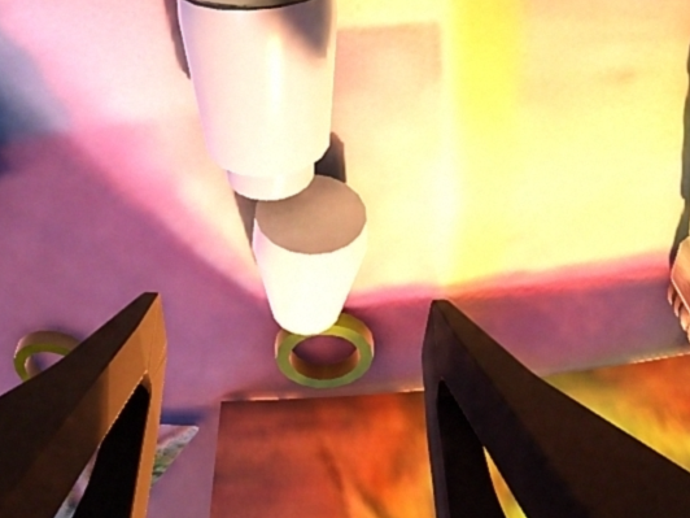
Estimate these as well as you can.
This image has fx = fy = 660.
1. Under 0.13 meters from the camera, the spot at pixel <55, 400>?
yes
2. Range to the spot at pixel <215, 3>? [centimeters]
roughly 11.7 centimeters
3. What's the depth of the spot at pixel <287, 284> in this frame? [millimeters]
roughly 169 millimeters
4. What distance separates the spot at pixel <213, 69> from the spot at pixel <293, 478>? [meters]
roughly 0.147 meters
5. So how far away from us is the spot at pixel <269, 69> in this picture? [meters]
roughly 0.126 meters
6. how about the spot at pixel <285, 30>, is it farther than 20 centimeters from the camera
no
